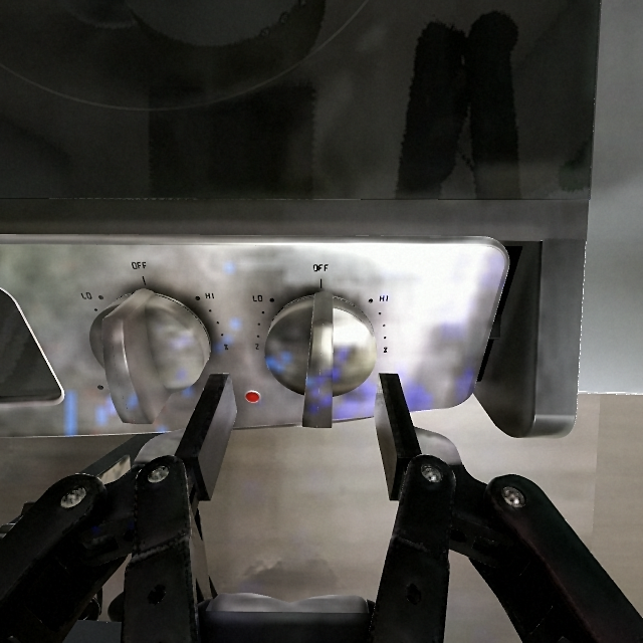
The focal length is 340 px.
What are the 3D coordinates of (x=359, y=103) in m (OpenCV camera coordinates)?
(0.016, -0.090, 0.142)

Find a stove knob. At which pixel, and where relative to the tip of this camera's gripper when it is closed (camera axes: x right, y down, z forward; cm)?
(130, 339), offset (-6.8, -1.9, -0.4)

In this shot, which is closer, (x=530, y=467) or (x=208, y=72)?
(x=208, y=72)

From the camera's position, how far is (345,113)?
14.2 cm

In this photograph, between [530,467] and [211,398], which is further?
[530,467]

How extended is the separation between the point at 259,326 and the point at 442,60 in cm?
13.6

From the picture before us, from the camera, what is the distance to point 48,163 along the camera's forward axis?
146 mm

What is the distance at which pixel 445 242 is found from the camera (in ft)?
0.461

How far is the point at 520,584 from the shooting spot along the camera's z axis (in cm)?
8.7

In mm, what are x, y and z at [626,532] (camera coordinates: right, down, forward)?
(971, 673, 1093)

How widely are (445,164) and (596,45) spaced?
0.246 ft

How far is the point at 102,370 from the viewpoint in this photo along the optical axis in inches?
7.09

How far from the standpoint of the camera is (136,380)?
0.138 meters

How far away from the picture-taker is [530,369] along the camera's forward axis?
0.150 m

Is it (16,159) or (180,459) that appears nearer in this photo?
(180,459)

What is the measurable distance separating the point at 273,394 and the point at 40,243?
0.409 ft

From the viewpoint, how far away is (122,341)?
0.424ft

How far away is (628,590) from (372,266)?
5.327 ft
